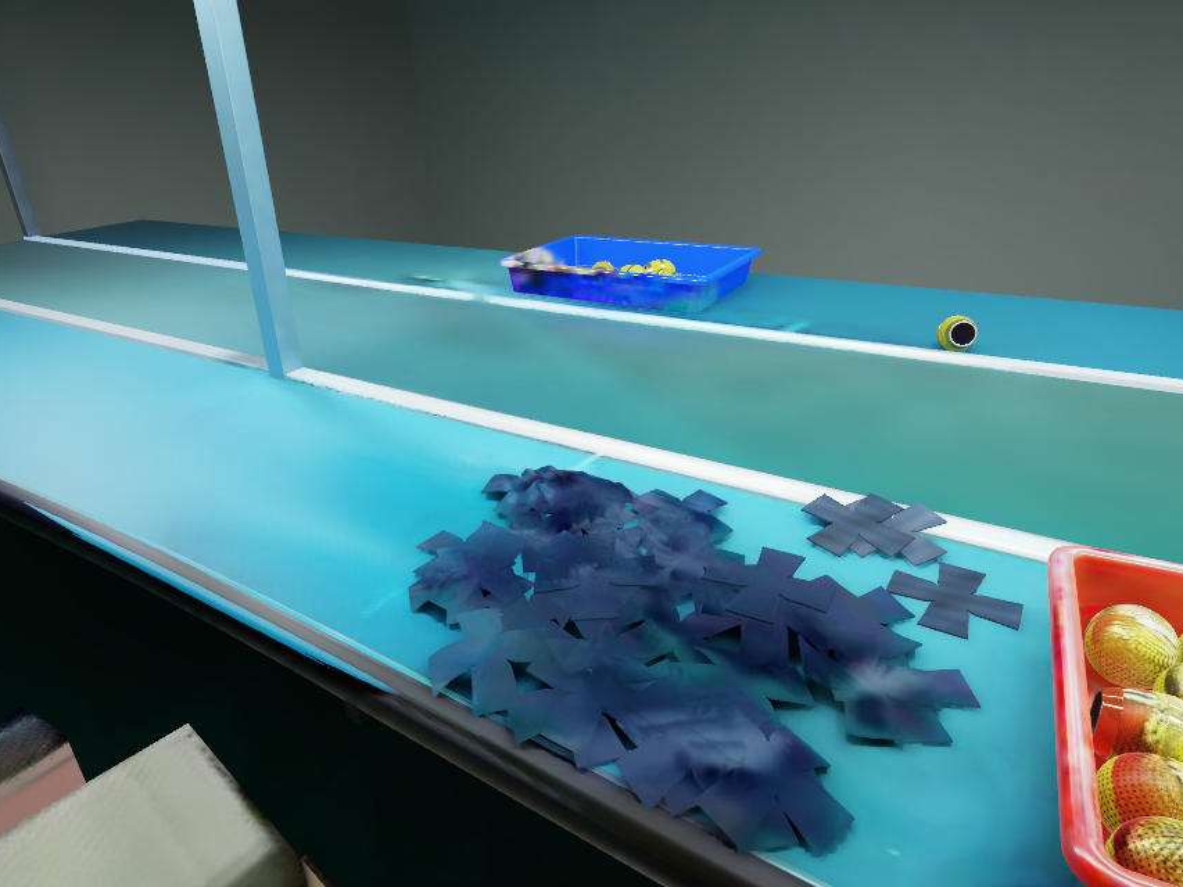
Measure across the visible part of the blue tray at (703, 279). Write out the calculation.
True span ~ 51.6 cm
Opposite edges: (500, 264), (745, 281)
Apparent span = sqrt((745 - 500)**2 + (281 - 264)**2) = 246 px
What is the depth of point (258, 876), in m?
0.724
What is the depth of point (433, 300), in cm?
164.0
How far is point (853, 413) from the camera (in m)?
0.996
